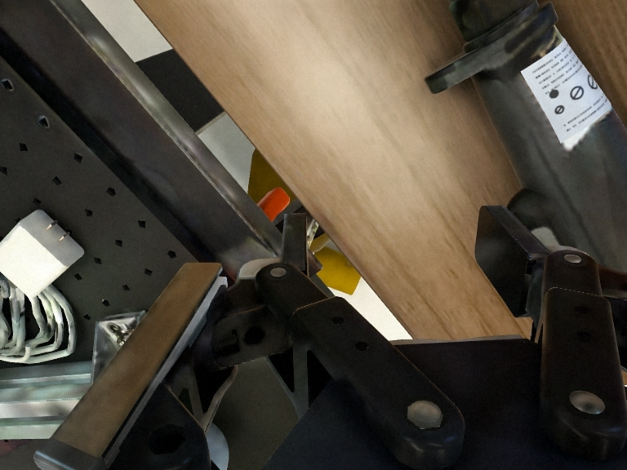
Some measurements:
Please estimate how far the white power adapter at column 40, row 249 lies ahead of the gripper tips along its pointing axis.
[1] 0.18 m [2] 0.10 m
2
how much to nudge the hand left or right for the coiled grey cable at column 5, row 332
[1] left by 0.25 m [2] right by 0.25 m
1
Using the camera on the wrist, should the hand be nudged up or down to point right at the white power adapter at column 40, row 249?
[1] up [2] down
2
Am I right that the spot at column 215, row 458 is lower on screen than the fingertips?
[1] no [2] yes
2
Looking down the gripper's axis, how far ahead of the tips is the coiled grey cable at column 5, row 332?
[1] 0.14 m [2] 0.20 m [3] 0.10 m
1
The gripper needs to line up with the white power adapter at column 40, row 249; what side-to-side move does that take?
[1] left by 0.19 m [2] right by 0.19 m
1
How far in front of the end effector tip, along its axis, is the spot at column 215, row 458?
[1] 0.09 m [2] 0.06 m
1
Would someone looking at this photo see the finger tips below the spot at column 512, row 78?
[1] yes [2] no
1
